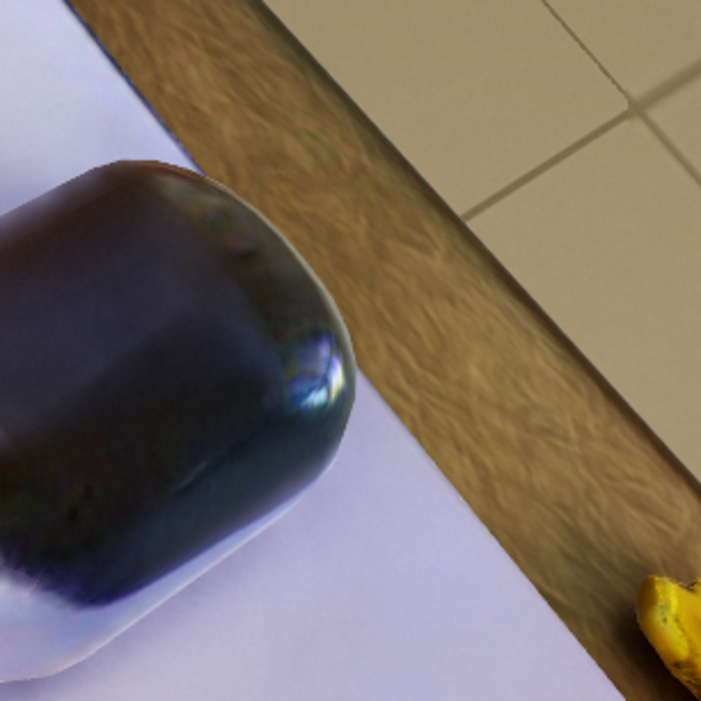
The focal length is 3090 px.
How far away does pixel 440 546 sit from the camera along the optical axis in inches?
20.12

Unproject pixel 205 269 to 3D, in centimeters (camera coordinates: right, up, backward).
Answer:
(-2.2, 1.2, -45.8)

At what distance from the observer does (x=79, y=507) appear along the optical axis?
0.423 meters

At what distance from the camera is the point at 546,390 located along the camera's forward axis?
55.3 centimetres

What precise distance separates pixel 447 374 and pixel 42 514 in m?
0.133

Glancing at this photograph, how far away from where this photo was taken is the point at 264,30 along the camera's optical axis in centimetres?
56.6

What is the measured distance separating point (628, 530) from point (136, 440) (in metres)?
0.138

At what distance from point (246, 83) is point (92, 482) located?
0.145m

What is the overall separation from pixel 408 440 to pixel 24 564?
11.6 cm

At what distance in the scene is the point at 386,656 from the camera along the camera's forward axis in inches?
19.24

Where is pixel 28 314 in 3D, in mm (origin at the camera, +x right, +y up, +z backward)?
(-45, 5, -433)

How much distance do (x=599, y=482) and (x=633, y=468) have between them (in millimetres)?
11

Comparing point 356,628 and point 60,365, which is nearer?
point 60,365

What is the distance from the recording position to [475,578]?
1.677 ft

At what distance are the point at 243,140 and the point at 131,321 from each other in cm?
10.7

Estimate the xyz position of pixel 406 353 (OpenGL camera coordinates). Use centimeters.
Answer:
(1.0, -0.1, -53.6)

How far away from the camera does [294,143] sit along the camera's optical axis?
0.551 meters

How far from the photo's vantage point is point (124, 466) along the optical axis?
0.429m

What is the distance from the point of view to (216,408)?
0.446 meters
